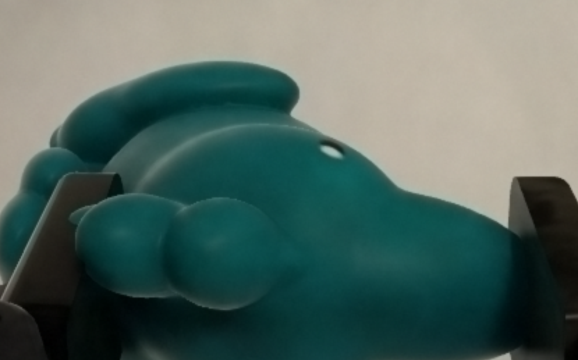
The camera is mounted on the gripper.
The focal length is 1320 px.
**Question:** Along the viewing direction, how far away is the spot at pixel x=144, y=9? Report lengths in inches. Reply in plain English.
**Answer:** That's 13 inches.

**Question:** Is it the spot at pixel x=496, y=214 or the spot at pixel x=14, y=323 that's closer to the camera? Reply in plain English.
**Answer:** The closer one is the spot at pixel x=14, y=323.

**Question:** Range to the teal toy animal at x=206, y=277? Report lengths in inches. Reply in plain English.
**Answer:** It's about 5 inches away.

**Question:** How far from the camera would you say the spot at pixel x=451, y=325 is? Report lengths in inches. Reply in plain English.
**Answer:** Roughly 6 inches from the viewpoint.

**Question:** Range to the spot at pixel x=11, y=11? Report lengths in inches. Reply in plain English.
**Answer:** The depth is 12 inches.

